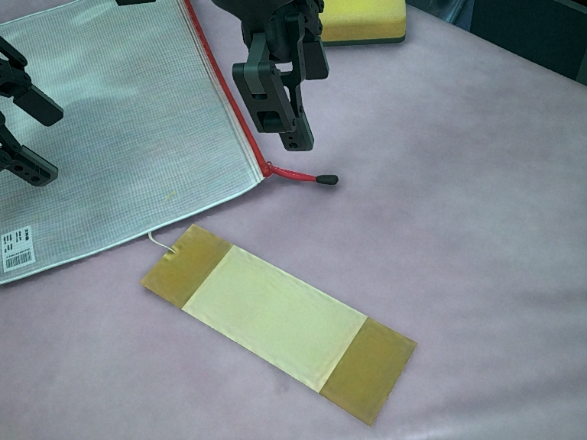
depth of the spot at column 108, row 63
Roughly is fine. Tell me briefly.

66 centimetres.

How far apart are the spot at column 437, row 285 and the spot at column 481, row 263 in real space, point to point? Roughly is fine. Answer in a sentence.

It comes to 4 centimetres.

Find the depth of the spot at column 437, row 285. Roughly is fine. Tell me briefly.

About 49 centimetres from the camera.

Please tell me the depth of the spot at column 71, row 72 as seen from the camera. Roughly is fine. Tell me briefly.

Close to 66 centimetres.

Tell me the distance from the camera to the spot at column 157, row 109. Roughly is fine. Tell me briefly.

Around 62 centimetres.

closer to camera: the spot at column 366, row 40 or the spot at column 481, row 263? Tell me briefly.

The spot at column 481, row 263, I think.

